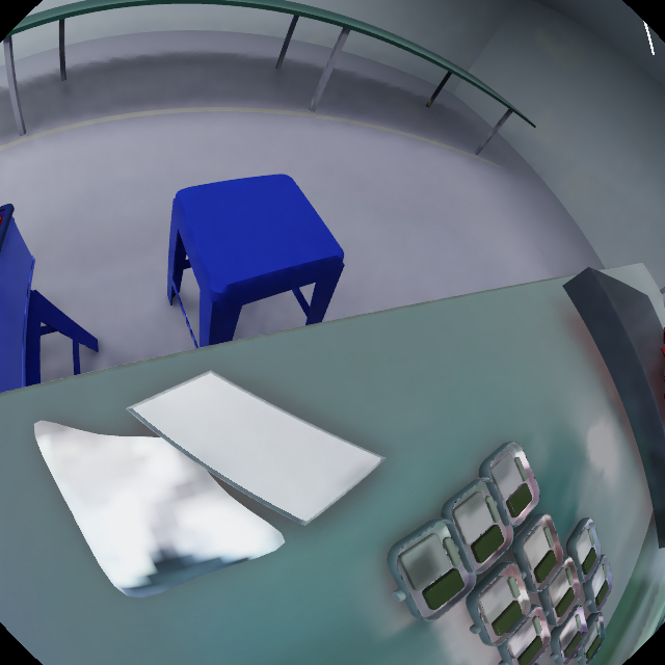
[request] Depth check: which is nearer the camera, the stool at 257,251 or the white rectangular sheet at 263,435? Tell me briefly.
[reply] the white rectangular sheet
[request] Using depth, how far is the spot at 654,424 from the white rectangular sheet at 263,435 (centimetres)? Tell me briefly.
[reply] Somewhere around 41.1 cm.
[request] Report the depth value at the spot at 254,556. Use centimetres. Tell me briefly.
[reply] 9.8 cm, roughly.
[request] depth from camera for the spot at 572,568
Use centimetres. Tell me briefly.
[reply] Looks like 12.0 cm.
